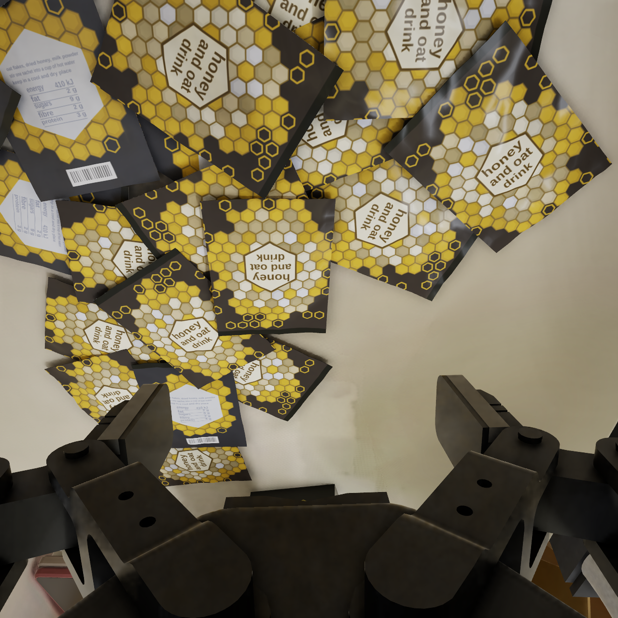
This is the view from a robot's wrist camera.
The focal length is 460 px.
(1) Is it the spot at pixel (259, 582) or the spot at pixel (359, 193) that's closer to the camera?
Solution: the spot at pixel (259, 582)
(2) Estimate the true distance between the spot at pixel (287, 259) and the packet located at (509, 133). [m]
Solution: roughly 0.137 m
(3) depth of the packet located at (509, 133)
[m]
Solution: roughly 0.236 m
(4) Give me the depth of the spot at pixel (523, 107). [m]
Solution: roughly 0.231 m
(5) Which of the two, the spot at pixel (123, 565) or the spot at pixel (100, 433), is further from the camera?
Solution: the spot at pixel (100, 433)
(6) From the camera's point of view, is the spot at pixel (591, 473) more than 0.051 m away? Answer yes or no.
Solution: yes
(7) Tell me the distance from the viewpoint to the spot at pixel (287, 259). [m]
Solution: roughly 0.282 m
